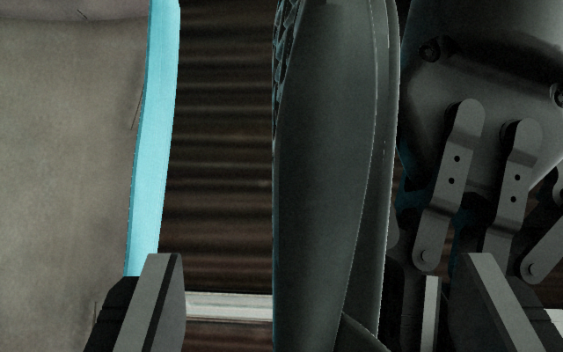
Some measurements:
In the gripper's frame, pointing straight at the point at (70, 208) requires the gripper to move down.
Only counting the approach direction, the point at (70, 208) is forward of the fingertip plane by 22.2 cm.
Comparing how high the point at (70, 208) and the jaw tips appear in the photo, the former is higher.
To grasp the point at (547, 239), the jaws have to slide right.
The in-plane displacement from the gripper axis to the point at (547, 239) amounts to 10.0 cm right and 4.9 cm down.
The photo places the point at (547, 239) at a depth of 25.1 cm.
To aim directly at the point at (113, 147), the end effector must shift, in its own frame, down.
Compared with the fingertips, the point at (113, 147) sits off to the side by 11.8 cm left.
